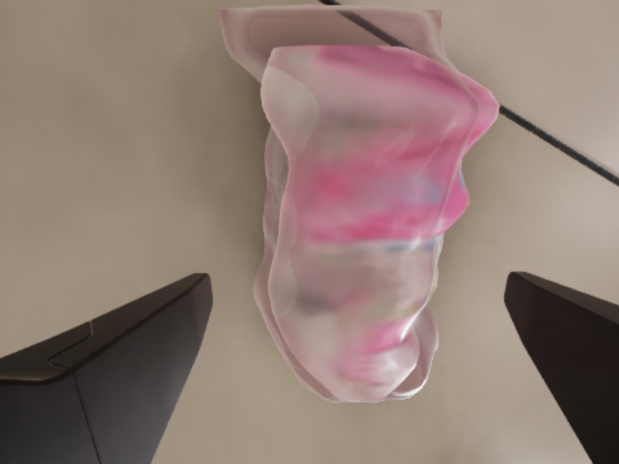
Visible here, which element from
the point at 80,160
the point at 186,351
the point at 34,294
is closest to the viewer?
the point at 186,351

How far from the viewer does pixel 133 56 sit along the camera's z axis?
0.14 meters

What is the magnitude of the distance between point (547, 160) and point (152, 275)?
169 mm

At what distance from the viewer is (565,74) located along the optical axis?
0.13m

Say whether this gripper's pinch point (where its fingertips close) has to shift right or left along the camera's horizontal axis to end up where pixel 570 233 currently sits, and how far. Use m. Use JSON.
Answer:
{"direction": "right", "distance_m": 0.097}

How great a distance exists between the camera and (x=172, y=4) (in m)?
0.13

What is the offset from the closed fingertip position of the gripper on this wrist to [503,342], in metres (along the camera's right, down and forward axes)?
(0.078, 0.036, 0.064)

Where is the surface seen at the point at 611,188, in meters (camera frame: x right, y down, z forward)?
(0.125, -0.018, 0.144)

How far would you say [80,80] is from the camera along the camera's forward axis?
0.14m

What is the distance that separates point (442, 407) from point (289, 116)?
0.17 meters

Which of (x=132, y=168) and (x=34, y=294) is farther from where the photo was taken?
(x=34, y=294)

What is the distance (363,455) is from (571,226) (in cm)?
15.8

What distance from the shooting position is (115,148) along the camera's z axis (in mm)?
147

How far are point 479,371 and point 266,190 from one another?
0.14m

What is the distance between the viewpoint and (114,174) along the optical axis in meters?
0.15

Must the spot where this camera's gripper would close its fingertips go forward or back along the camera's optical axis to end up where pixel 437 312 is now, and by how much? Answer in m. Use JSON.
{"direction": "forward", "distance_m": 0.059}

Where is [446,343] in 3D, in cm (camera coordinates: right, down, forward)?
(6.6, 5.3, 17.4)

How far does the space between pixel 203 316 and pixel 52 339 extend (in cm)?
3.8

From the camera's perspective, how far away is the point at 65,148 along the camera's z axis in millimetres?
148

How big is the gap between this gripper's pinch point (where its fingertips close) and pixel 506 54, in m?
0.10

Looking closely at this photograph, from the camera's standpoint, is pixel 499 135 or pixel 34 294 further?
pixel 34 294

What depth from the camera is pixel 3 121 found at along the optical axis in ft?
0.48

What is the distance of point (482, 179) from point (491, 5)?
2.41 inches

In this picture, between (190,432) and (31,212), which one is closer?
(31,212)

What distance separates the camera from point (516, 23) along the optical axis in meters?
0.12

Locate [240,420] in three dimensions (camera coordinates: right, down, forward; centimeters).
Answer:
(-3.4, 9.6, 19.5)

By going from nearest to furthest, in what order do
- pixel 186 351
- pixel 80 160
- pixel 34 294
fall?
pixel 186 351, pixel 80 160, pixel 34 294
